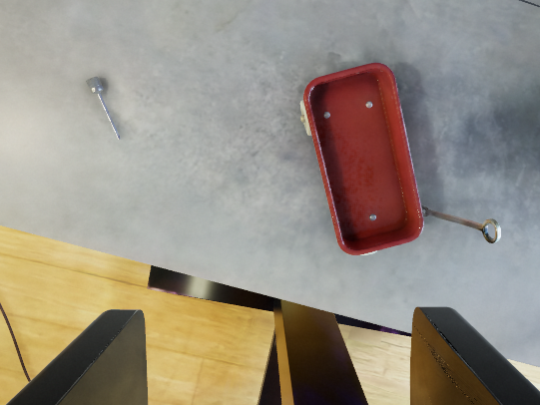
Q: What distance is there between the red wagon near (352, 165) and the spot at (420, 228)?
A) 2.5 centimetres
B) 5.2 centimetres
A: B
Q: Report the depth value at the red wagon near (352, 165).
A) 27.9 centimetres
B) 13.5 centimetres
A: A
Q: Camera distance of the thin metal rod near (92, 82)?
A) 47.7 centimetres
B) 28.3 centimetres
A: B
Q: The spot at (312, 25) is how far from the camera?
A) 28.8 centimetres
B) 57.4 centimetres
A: A
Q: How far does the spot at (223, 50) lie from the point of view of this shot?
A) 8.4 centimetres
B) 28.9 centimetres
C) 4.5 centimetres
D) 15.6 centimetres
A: B
